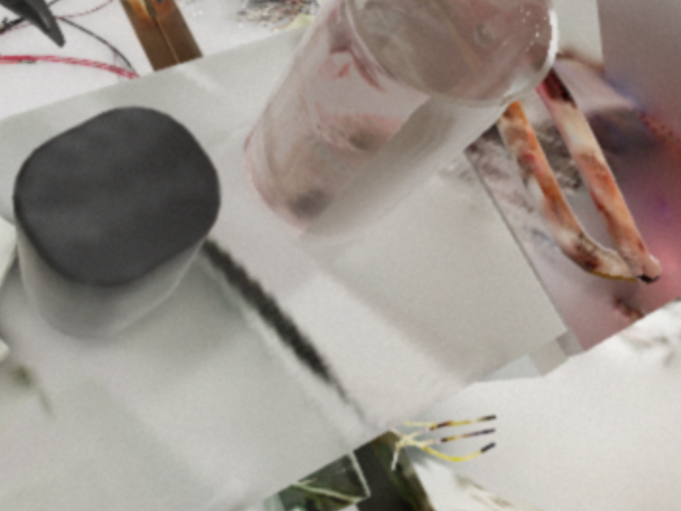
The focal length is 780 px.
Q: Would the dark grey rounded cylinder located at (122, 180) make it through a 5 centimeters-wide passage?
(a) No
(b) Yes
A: a
